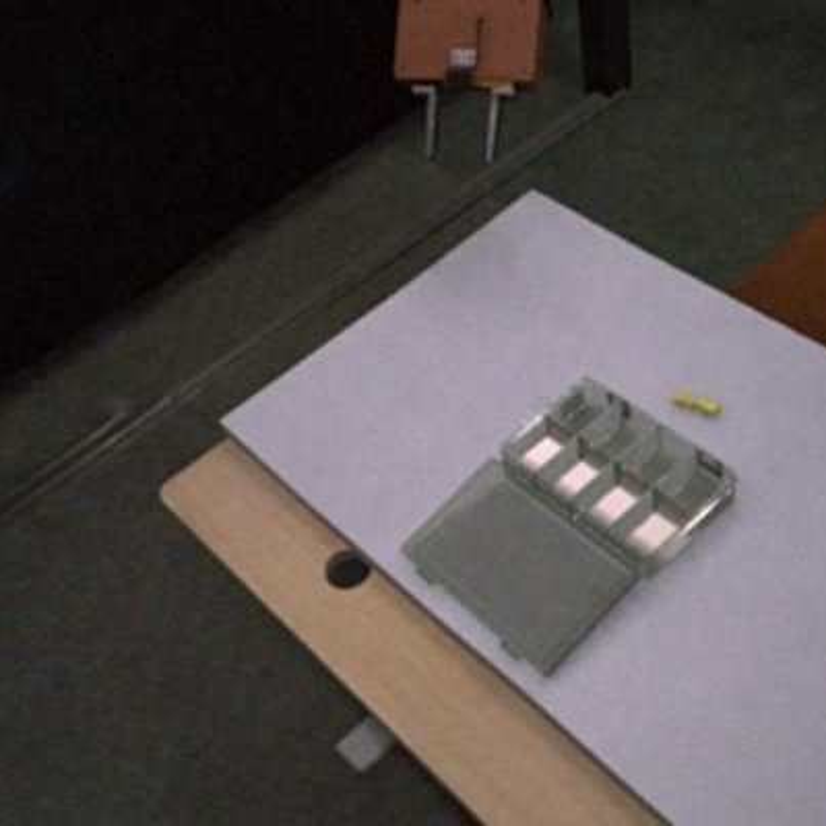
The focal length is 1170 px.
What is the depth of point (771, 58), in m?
2.645
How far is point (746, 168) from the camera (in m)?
2.413
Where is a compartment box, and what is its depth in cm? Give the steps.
Pixel: (539, 604)
Edge pixels: (497, 451), (640, 580)
Span in the image = √((640 - 497)² + (580 - 451)²) = 193 px
Physical span ≈ 19.5 cm
Distance = focal length · physical span / span in the image = 1170 · 19.5 / 193 = 118.2 cm
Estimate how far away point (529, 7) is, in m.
1.260
